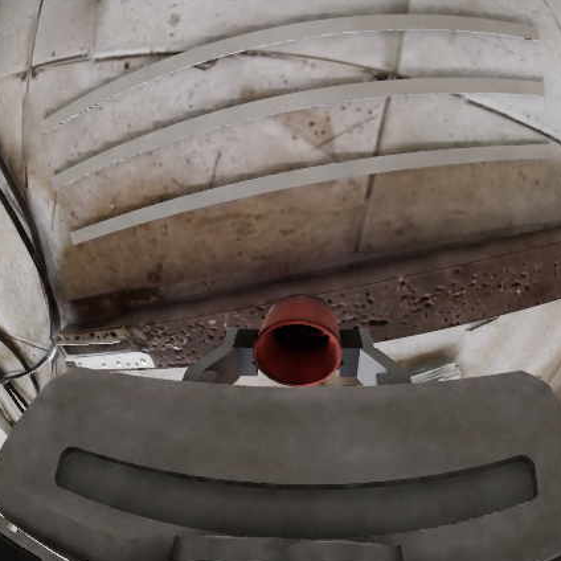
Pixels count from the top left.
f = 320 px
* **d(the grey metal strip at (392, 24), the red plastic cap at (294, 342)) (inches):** 8.4
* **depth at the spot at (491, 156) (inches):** 7.2
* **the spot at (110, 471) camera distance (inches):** 2.9
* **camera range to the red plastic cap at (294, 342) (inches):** 6.5
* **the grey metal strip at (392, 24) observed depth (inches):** 6.0
